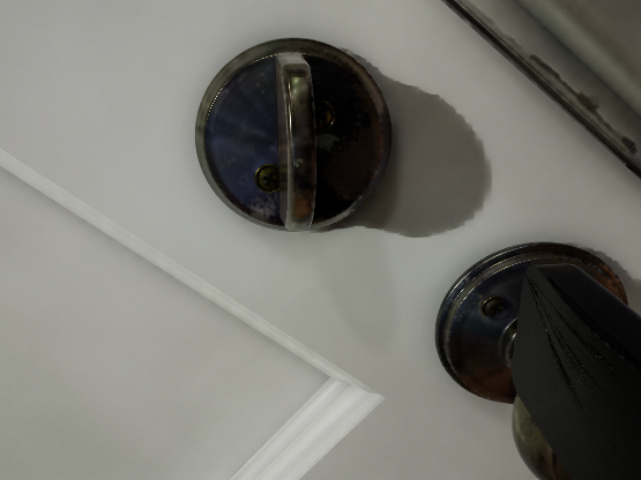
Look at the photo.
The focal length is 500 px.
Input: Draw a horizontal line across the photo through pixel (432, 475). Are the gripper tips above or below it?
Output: above
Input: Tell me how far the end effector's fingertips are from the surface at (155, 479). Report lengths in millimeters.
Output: 196 mm
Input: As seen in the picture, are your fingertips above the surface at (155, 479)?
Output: yes
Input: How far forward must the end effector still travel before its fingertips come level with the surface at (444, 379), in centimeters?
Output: 8.3 cm
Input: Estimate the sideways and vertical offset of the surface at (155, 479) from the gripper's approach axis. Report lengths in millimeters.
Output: left 56 mm / down 157 mm
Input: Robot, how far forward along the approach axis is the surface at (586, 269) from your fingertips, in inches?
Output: 2.8 in
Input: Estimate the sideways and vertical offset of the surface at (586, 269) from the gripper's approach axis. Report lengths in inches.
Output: right 4.2 in / down 1.2 in
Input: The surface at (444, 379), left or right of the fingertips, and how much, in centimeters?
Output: right 6.8 cm
